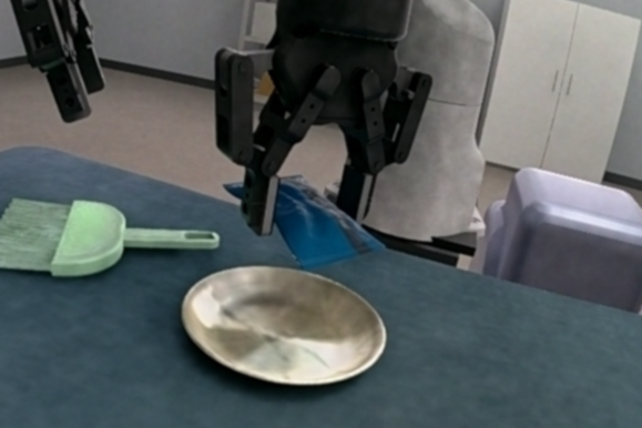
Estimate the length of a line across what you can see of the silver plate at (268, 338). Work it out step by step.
Real size ≈ 13.7 cm
Opposite edges: (181, 305), (384, 345)
Size in pixels = √((384 - 181)² + (345 - 305)²) = 207 px
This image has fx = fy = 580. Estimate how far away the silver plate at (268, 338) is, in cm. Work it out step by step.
Depth = focal length × real size / size in pixels = 580 × 13.7 / 207 = 38.4 cm
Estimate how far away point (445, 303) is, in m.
0.454
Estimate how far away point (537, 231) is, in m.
0.646
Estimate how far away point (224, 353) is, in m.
0.352
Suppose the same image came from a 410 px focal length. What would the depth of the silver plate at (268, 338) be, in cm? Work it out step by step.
Depth = focal length × real size / size in pixels = 410 × 13.7 / 207 = 27.1 cm
